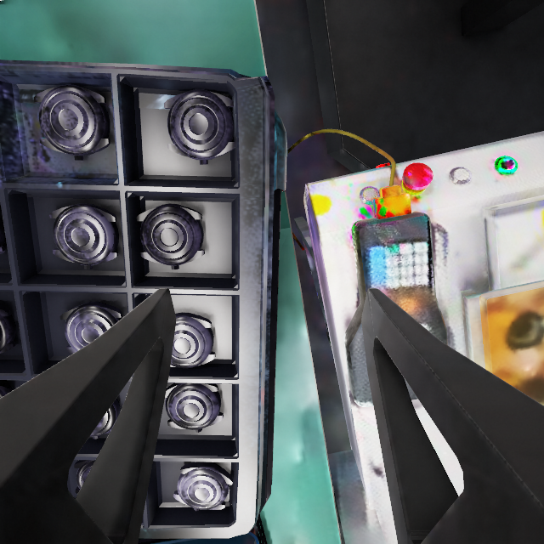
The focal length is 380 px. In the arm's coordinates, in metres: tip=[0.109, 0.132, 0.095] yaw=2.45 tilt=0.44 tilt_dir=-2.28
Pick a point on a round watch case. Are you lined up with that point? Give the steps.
Round watch case: pixel (204, 110)
Going straight down, the gripper lands at: (268, 234)
Error right in the image ≈ -0.037 m
Error up in the image ≈ 0.075 m
Image right, in the arm's axes = (cos(yaw), sin(yaw)) = (cos(2.45), sin(2.45)) = (-0.770, 0.638)
Image up, in the arm's axes = (-sin(yaw), cos(yaw)) = (-0.638, -0.770)
Move = error right × image right + error up × image up = -0.037 × (-0.770, 0.638) + 0.075 × (-0.638, -0.770) = (-0.019, -0.081) m
Target = tip + move = (0.109, 0.132) + (-0.019, -0.081) = (0.090, 0.051) m
Distance to move = √((-0.019)² + (-0.081)²) = 0.083 m
Lined up (within 0.02 m)? 0.083 ≥ 0.02, so no
